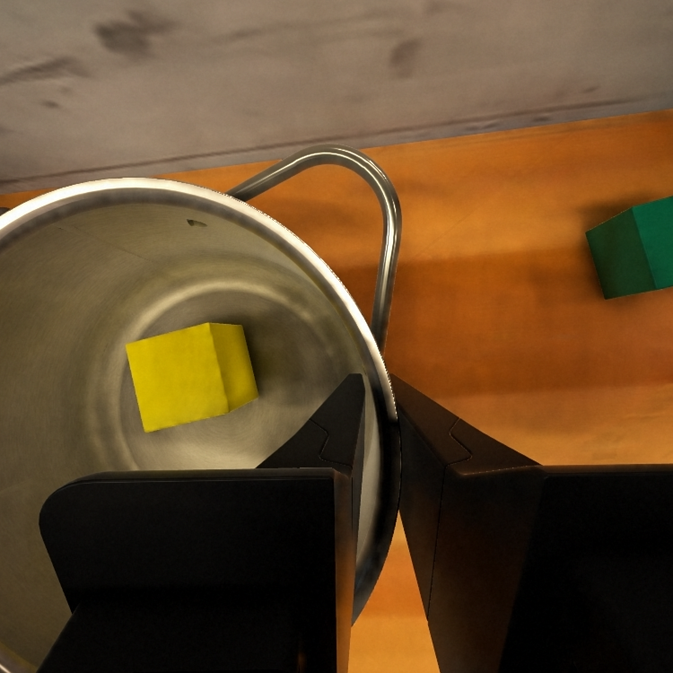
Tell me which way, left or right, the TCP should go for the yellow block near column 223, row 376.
Left

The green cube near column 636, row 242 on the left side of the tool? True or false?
False

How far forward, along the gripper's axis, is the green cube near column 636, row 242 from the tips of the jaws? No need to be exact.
Approx. 0.03 m

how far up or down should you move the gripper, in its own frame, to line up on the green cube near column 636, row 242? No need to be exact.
Up: 0.04 m

